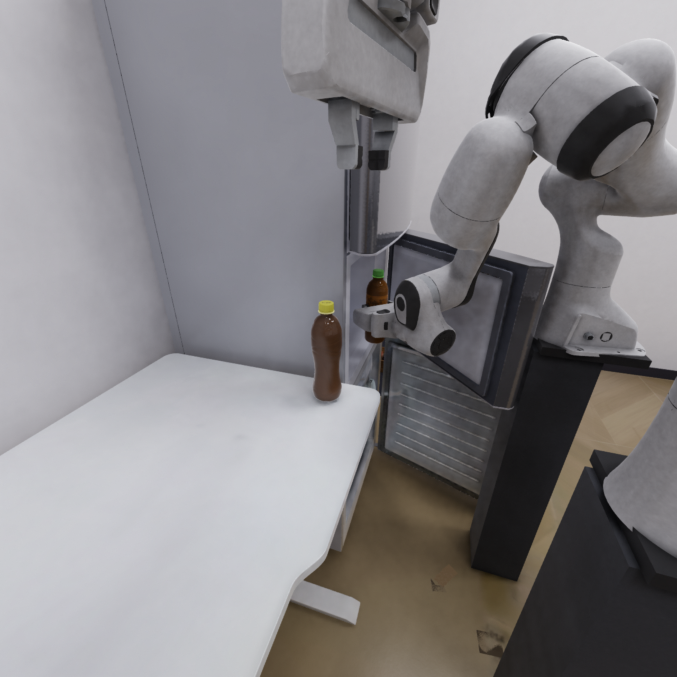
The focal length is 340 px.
Find the distance between point (x=107, y=603) and the dark brown drink bottle at (x=330, y=331). About 0.489 meters apart.
Find the distance between the amber drink bottle at (x=373, y=299) and point (x=438, y=336). About 0.272 meters apart.
Find the distance between point (x=389, y=354) and point (x=457, y=281). About 0.607 meters apart.
